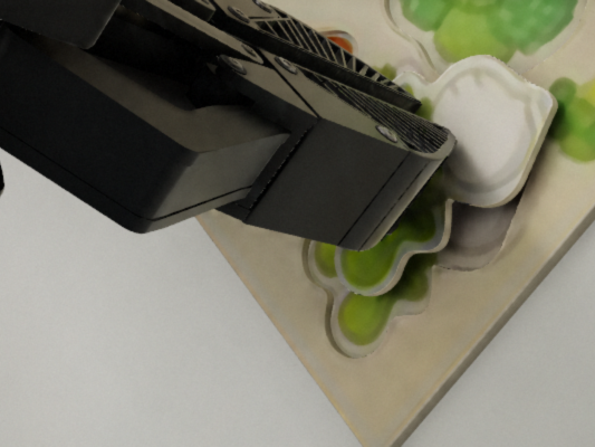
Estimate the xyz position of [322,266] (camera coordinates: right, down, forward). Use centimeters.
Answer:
(0.7, 1.2, 27.7)

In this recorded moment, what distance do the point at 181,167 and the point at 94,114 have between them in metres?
0.014

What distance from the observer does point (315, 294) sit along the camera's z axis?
273mm

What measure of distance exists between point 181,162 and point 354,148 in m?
0.056

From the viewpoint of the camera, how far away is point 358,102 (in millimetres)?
206

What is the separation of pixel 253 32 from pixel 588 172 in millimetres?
84

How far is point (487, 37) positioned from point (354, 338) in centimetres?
8.6

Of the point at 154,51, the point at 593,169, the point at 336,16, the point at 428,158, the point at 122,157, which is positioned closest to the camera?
the point at 122,157

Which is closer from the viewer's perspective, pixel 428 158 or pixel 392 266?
pixel 428 158

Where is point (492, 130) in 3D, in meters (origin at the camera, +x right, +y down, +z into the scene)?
(0.047, -0.022, 0.236)

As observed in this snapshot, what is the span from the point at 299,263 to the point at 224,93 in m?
0.114

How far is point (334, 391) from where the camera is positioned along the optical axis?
10.35 inches

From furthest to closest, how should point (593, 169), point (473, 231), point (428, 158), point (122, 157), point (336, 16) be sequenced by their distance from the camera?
point (336, 16) > point (473, 231) > point (593, 169) > point (428, 158) > point (122, 157)

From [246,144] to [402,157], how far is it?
0.165 ft

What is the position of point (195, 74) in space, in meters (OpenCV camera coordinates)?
(-0.021, -0.030, 0.201)

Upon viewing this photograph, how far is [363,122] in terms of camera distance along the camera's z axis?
194 mm

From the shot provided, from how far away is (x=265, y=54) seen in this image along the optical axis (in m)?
0.190

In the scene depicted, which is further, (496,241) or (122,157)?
(496,241)

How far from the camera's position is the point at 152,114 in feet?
0.462

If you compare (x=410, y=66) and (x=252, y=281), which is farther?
(x=252, y=281)

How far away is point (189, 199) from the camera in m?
0.153

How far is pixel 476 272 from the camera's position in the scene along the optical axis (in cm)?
24.1

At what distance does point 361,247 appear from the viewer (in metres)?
0.211
